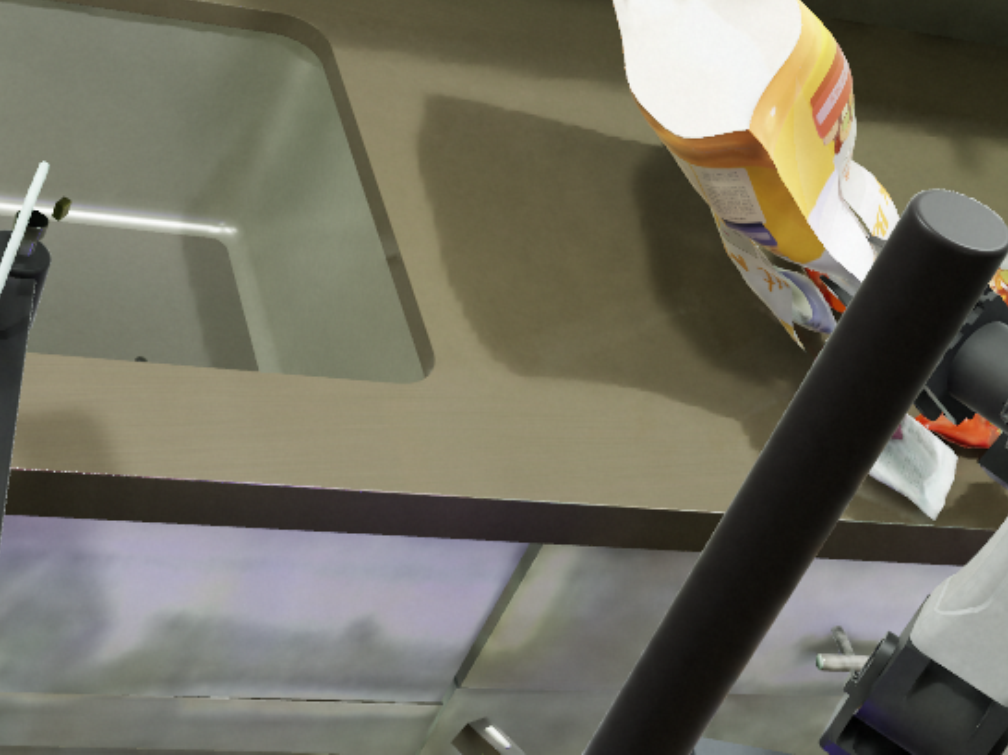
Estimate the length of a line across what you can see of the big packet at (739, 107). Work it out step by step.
Real size ≈ 12.6 cm
Endpoints: (668, 151), (839, 46)
Size in the image = sqrt((839 - 668)^2 + (151 - 46)^2) = 201 px
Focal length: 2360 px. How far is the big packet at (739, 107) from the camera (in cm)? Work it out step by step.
Depth = focal length * real size / size in the image = 2360 * 12.6 / 201 = 147.9 cm
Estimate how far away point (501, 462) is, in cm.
147.8
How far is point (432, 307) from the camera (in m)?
1.570
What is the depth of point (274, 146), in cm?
185.1
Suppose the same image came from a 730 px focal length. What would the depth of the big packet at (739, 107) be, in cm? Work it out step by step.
Depth = focal length * real size / size in the image = 730 * 12.6 / 201 = 45.8 cm
